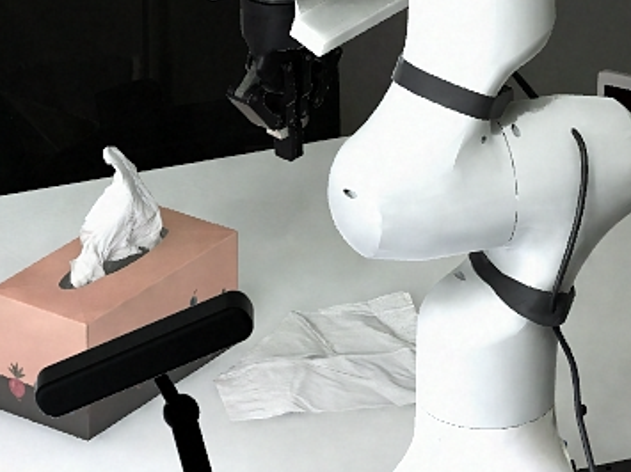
I want to know how far the spot at (x=580, y=339) is from the camera. Reply in plain English.

I'd estimate 3.97 metres.

Camera-to-white tissue at (x=294, y=366) range? Reply in plain English.

Roughly 3.89 metres.

So which is further, the spot at (x=57, y=228) or the spot at (x=495, y=334)? Reply in plain English.

The spot at (x=57, y=228), it's more distant.

